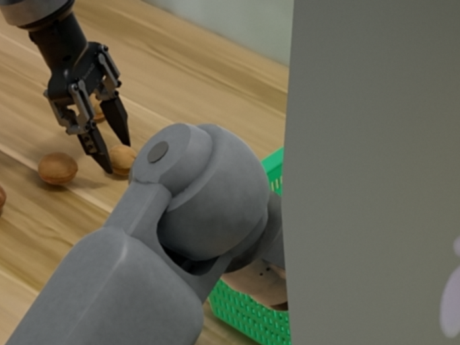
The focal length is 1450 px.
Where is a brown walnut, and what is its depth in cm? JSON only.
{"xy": [57, 164], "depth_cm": 153.8}
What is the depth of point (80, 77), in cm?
149.7
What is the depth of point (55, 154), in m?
1.545
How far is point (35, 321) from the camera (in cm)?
98.9
